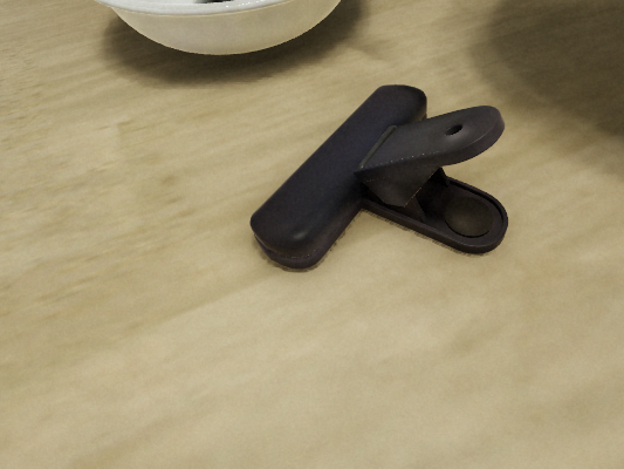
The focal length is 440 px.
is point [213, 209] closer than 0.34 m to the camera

yes

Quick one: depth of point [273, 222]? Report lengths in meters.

about 0.121 m

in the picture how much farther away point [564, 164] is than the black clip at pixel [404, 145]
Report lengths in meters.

about 0.022 m

